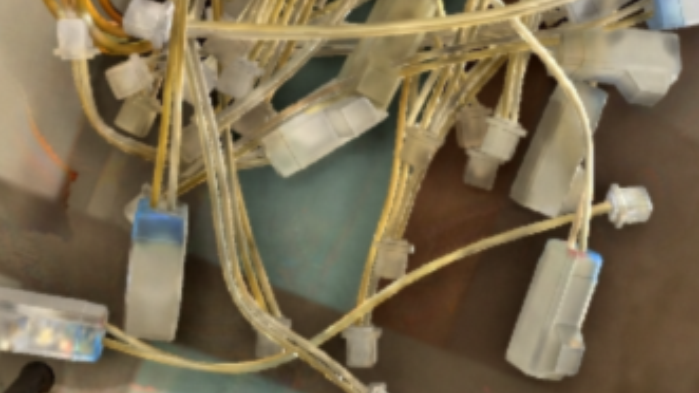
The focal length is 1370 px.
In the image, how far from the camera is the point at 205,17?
0.900 feet

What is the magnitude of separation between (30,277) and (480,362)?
0.308ft

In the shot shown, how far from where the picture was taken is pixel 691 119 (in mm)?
283

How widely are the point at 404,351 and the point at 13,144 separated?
0.09 m

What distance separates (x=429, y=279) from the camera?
0.932 feet

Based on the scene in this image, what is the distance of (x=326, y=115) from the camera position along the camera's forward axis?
26.7 cm

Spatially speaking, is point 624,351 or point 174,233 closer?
point 174,233

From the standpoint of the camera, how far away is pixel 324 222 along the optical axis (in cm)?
28.1

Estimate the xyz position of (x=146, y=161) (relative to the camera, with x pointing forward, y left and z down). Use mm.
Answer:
(278, 41, -7)

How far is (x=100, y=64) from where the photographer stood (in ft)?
0.90

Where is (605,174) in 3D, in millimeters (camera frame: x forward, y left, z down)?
(283, -53, -5)

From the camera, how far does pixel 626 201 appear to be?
0.28 m

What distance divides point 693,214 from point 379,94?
0.241 ft

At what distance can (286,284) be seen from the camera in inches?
11.13

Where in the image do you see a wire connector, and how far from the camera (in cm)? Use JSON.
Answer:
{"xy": [45, 332], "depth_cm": 27.0}

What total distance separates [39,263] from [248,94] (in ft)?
0.19
